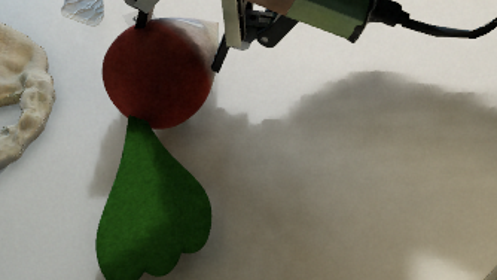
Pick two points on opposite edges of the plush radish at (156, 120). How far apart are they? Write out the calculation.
Actual size ≈ 16.8 cm
Edges: (151, 275), (161, 17)
Apparent size = √((161 − 151)² + (275 − 17)²) = 258 px
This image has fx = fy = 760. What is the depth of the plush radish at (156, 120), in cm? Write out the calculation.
Distance = focal length × actual size ÷ apparent size = 760 × 16.8 ÷ 258 = 49.5 cm
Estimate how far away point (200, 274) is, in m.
0.459
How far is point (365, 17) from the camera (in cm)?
34.6
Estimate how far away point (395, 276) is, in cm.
44.0
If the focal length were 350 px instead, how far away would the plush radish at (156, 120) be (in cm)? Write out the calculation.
Distance = focal length × actual size ÷ apparent size = 350 × 16.8 ÷ 258 = 22.8 cm
